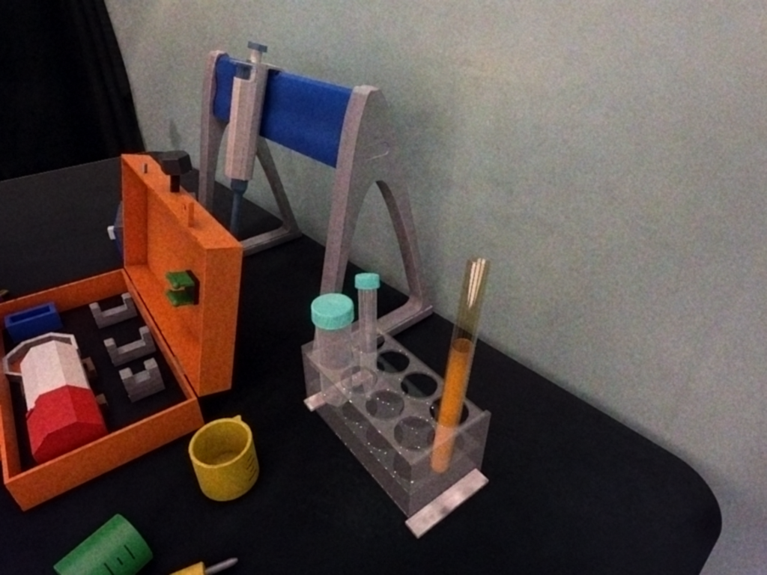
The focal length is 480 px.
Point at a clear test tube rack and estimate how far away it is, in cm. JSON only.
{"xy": [452, 472], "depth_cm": 36.7}
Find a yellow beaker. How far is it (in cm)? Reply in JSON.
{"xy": [219, 454], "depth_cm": 41.9}
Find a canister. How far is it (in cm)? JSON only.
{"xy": [52, 363], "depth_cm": 44.0}
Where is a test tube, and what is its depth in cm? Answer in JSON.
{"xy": [470, 290], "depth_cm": 34.0}
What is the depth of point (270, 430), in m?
0.448
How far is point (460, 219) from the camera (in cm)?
53.1
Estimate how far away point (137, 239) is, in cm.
60.7
